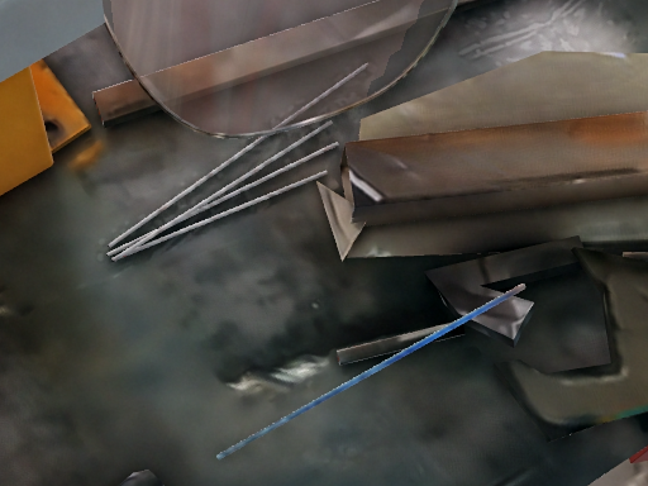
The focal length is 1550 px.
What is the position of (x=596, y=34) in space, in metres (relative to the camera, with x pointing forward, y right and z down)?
(1.262, 0.221, -0.169)

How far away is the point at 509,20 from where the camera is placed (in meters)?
1.26

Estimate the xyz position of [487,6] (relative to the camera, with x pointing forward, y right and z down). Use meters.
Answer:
(1.264, 0.133, -0.192)

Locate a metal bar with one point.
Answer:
(120, 98)

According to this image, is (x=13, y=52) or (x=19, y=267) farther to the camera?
(x=19, y=267)

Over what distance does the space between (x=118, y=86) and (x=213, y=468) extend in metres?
0.31

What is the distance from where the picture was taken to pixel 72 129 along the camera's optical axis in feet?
3.92

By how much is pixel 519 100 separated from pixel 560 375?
238 millimetres

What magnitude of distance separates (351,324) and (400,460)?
10.8cm

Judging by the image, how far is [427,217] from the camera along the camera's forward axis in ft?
3.91

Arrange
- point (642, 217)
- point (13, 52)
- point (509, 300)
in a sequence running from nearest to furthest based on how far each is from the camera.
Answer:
point (13, 52) < point (509, 300) < point (642, 217)

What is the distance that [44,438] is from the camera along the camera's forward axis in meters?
1.12

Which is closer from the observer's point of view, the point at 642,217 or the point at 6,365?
the point at 6,365

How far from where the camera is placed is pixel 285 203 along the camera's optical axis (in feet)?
3.92

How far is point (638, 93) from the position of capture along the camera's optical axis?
1.25 meters

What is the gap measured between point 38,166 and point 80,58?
0.346 feet

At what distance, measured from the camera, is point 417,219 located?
119.3cm

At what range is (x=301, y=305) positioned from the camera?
1.17 meters
